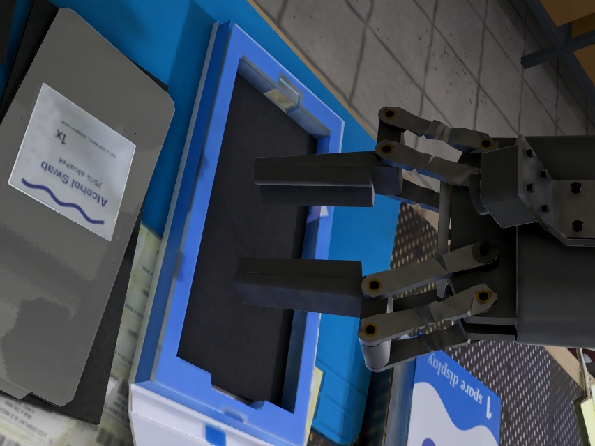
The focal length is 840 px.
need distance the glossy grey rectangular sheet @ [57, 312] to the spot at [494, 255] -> 177mm.
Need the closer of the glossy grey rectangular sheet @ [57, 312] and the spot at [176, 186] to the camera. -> The glossy grey rectangular sheet @ [57, 312].
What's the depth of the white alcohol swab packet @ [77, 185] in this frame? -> 356mm.
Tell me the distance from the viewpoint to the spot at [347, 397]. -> 482mm.
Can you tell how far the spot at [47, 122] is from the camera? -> 353mm.
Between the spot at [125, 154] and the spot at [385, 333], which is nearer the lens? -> The spot at [385, 333].
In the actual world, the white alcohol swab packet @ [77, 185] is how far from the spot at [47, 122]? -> 29mm.
